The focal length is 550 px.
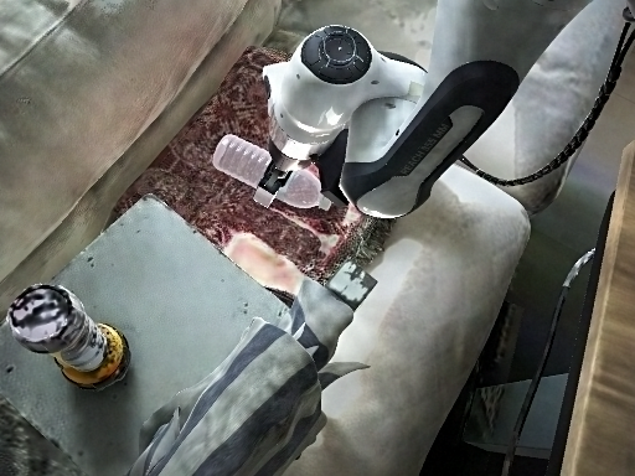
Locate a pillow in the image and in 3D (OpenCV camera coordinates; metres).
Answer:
(159,158), at (-0.256, -0.130, 0.893)

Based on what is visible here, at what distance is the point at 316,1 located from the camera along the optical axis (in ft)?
3.804

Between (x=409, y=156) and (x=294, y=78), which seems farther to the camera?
(x=294, y=78)

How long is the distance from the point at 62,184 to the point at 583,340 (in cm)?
71.1

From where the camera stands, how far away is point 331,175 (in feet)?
2.318

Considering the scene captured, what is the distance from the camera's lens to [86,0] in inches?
27.49

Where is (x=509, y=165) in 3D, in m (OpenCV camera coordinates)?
(0.381, -0.144, 1.096)

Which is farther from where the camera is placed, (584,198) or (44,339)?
(584,198)

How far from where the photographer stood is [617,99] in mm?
1714

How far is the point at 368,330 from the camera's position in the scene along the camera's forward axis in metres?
0.880

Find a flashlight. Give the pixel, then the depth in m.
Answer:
[96, 346], 0.495 m

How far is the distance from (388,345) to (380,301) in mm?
72

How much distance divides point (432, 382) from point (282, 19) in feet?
2.554

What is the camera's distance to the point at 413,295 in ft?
2.962

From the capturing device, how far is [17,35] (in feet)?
2.169

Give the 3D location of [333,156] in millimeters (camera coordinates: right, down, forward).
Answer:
(20, -106, 717)

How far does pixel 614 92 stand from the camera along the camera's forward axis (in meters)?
1.723

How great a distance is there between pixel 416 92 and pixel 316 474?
0.549m

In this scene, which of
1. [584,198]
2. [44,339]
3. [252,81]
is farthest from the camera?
[584,198]

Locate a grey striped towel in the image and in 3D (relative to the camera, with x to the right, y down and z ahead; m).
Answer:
(238, 430), at (-0.051, 0.125, 0.357)
